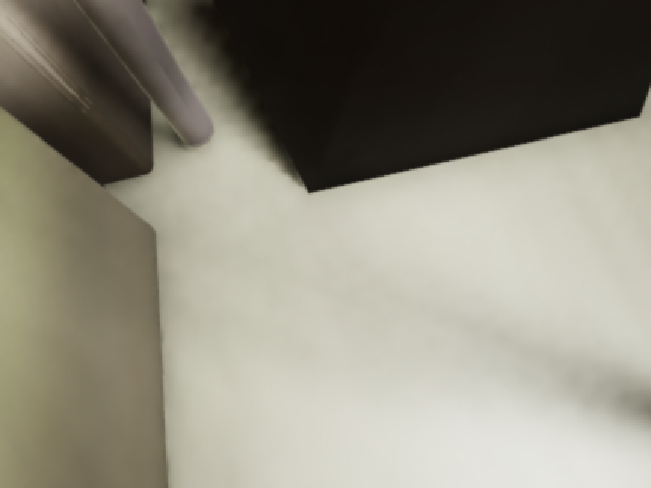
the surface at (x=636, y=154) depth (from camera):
0.117m
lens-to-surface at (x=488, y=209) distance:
0.118m
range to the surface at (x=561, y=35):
0.088m
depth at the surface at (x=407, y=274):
0.115m
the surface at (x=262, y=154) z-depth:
0.132m
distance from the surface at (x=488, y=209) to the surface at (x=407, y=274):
0.024m
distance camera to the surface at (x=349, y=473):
0.103m
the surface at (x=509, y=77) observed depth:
0.097m
